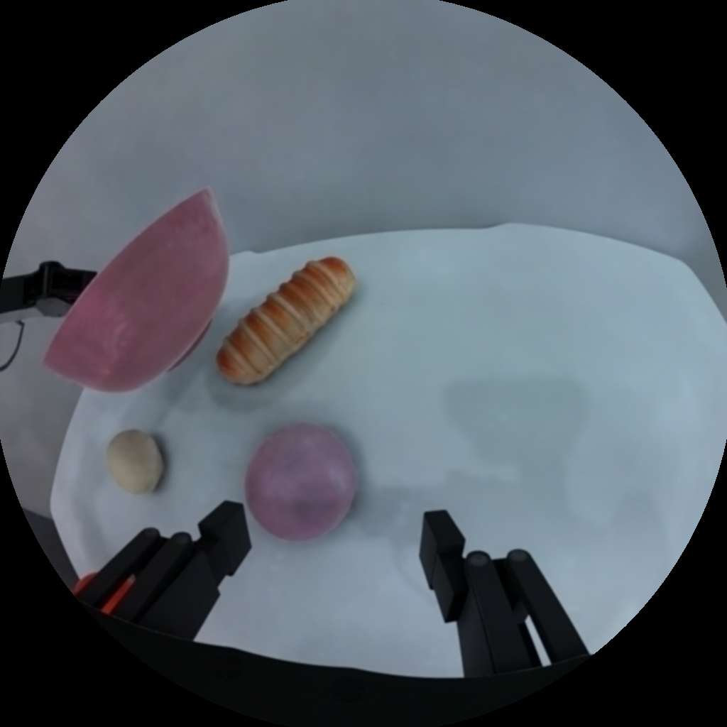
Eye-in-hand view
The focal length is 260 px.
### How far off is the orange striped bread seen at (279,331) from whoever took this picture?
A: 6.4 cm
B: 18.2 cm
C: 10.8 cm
B

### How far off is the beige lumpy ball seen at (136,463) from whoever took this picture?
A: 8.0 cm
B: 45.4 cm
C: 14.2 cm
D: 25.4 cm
C

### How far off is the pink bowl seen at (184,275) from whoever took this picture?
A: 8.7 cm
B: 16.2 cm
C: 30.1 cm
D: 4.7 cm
A

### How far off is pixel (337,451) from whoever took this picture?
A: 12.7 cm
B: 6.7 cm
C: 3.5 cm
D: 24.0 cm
A

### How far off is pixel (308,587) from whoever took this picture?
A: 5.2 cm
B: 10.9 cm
B

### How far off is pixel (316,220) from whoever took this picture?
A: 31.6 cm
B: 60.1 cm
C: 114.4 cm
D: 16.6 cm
A

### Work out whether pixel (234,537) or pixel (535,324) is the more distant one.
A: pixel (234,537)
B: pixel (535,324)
B

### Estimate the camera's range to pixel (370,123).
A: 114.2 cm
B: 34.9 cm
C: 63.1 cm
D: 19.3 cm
D

